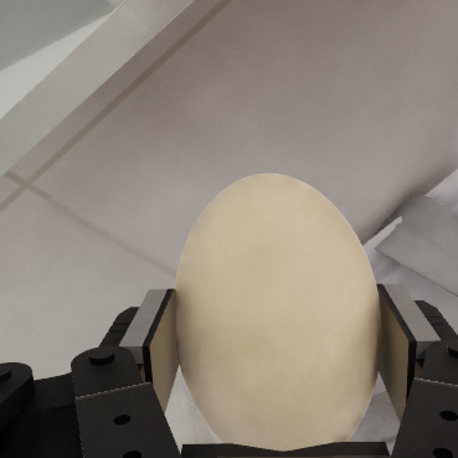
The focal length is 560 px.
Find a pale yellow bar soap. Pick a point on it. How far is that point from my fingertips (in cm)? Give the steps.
Where the fingertips would meet: at (275, 324), depth: about 15.1 cm
Pale yellow bar soap: at (283, 386), depth: about 13.4 cm
Ahead = object depth - fingertip depth = 13.4 - 15.1 = -1.7 cm
Right of the fingertips: about 0.1 cm
Down from the fingertips: about 1.2 cm
Straight-line distance = sqrt(ahead^2 + right^2 + down^2) = sqrt((-1.7)^2 + 0.1^2 + 1.2^2) = 2.1 cm
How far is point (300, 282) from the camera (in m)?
0.139
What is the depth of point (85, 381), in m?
0.102
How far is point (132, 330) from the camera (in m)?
0.125
